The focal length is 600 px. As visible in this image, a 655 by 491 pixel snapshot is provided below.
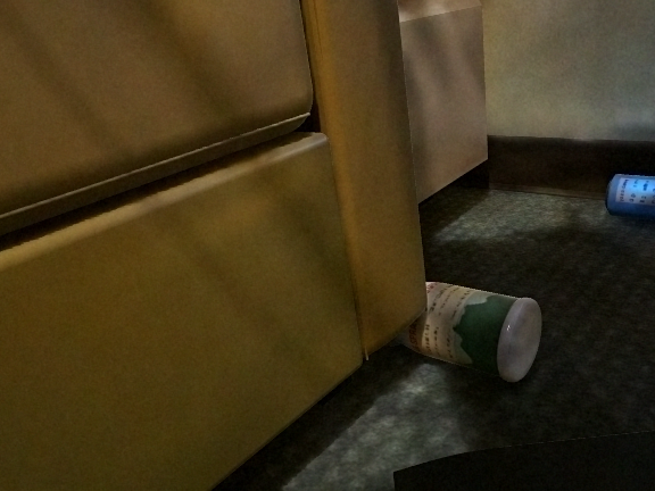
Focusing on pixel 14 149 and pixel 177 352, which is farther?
pixel 177 352

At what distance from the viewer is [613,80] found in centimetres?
95.0

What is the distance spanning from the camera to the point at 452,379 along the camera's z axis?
613 millimetres

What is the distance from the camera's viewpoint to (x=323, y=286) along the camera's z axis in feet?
1.574

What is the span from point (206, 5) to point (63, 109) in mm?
111

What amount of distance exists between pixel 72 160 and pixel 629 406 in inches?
19.65

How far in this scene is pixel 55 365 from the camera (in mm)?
324

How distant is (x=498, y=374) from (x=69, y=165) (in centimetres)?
42.9

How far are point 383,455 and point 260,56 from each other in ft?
1.133

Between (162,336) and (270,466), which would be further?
(270,466)

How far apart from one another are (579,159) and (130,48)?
0.886m

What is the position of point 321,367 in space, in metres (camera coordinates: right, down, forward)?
(-0.005, 0.100, 0.491)

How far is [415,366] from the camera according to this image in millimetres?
643

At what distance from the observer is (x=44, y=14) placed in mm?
294

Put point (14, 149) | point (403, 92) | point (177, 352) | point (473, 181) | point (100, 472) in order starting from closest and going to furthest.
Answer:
point (14, 149) → point (100, 472) → point (177, 352) → point (403, 92) → point (473, 181)

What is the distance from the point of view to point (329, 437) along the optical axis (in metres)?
0.558

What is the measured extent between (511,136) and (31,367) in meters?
0.960

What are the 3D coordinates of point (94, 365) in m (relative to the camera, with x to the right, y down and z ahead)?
(-0.130, 0.067, 0.342)

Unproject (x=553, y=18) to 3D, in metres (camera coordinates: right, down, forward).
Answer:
(0.369, -0.371, 0.977)

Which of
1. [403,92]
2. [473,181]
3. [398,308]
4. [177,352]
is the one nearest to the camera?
[177,352]

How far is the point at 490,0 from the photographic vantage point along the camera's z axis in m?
1.034

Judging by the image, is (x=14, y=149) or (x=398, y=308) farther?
(x=398, y=308)

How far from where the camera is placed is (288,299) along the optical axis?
452mm
